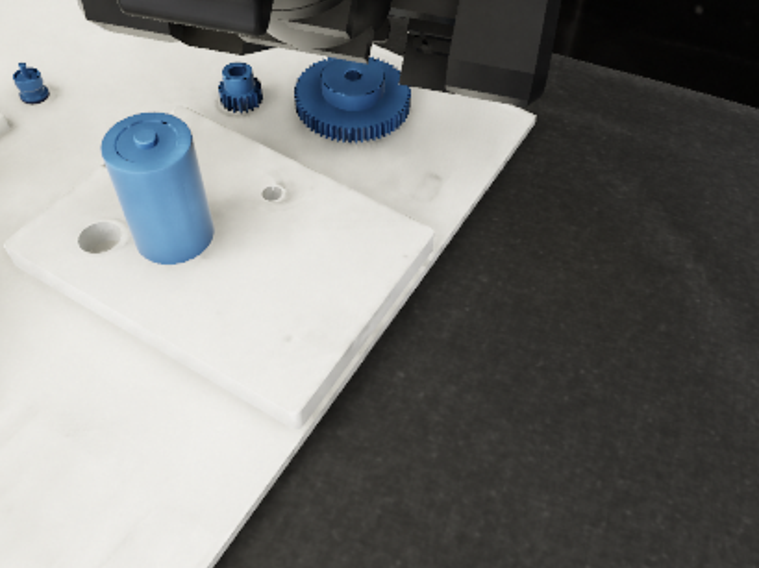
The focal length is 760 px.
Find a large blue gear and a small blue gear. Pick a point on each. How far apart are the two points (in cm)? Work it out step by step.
Large blue gear: pixel (321, 91), depth: about 40.9 cm
Small blue gear: pixel (245, 89), depth: about 39.8 cm
Offset across the image: about 3.7 cm
Depth offset = 40.9 - 39.8 = 1.1 cm
Straight-line distance = sqrt(offset across the image^2 + depth offset^2) = sqrt(3.7^2 + 1.1^2) = 3.9 cm
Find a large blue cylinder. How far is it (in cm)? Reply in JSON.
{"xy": [167, 185], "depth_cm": 28.7}
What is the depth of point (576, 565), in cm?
28.1
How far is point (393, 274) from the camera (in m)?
0.33
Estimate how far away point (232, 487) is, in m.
0.28
